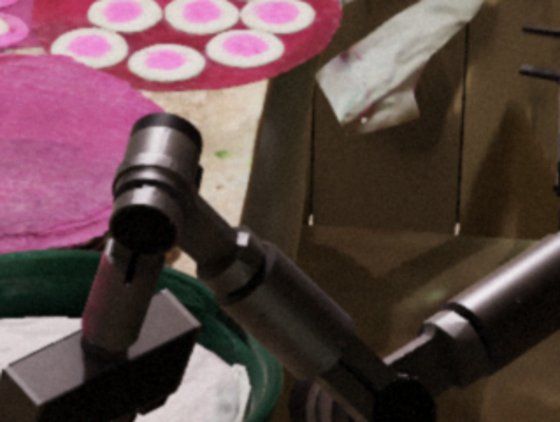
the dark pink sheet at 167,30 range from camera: 3.76 m
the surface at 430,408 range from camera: 2.56 m
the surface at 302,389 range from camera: 2.61 m
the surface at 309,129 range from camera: 4.94 m
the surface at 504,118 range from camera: 4.90 m
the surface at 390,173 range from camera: 4.97 m
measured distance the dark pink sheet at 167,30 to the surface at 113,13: 0.07 m
